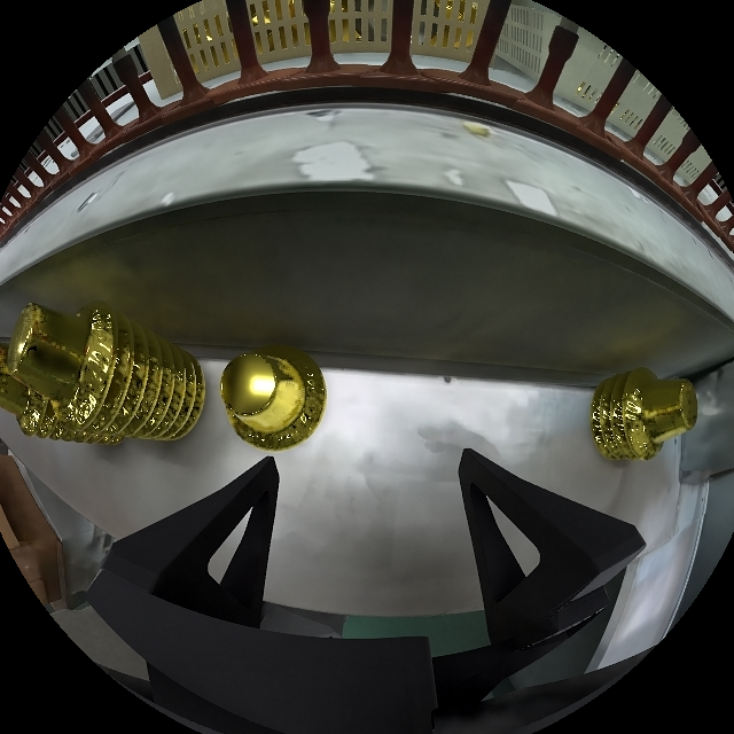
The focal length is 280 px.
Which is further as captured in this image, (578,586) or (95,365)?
(95,365)

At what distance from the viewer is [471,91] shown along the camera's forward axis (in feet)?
0.336

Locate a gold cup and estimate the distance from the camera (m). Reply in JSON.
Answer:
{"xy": [284, 384], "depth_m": 0.205}

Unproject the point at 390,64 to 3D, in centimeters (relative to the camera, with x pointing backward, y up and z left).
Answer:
(-9.9, 19.1, -1.5)

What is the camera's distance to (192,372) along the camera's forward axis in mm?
237

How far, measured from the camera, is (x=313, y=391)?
0.800 feet

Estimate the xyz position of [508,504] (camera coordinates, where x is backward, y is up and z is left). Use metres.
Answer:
(-0.067, -0.040, -0.041)

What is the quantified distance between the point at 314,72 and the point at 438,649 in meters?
1.456

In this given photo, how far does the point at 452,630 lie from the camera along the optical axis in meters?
0.687

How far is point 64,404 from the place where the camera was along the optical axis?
0.355ft

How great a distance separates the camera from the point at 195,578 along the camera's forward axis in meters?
0.043

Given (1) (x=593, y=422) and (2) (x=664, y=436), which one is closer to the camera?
(2) (x=664, y=436)

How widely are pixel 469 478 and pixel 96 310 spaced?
0.255m

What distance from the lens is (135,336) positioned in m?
0.167

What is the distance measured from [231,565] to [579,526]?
11.0 centimetres

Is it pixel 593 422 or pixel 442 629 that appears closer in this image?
pixel 593 422

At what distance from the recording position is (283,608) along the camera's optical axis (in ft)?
1.484

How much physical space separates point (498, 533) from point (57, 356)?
0.250 m
